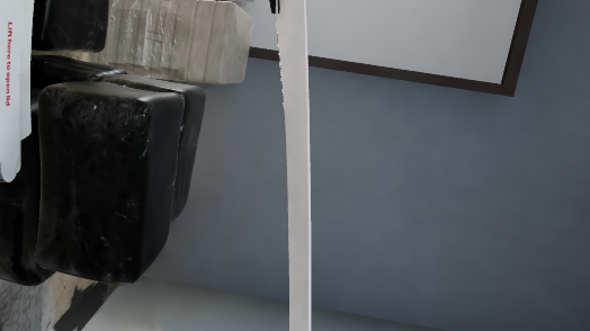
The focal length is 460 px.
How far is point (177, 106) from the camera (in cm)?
100.4
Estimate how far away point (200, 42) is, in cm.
195.6
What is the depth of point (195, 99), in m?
1.195
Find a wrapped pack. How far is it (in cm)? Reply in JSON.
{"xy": [96, 179], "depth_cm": 84.7}
